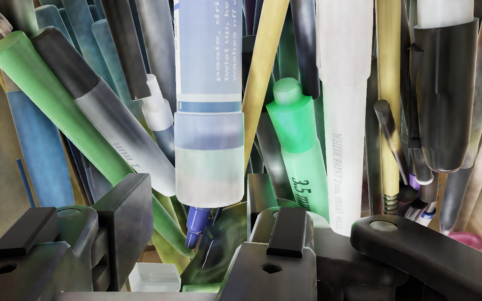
Need to know: does aligning with the grey marker located at <129, 145> require a leftward move of the jaws?
a: Yes
b: No
a
Need to know: does aligning with the spot at <339, 149> require a leftward move of the jaws?
a: Yes
b: No
b
Need to know: does aligning with the spot at <45, 15> require a leftward move of the jaws?
a: Yes
b: No
a
Need to know: does aligning with the spot at <162, 192> require a leftward move of the jaws?
a: No
b: Yes
b
how far is the spot at <45, 15> off the gripper line vertically in the hand cam
a: up 6.4 cm
b: down 6.4 cm
a
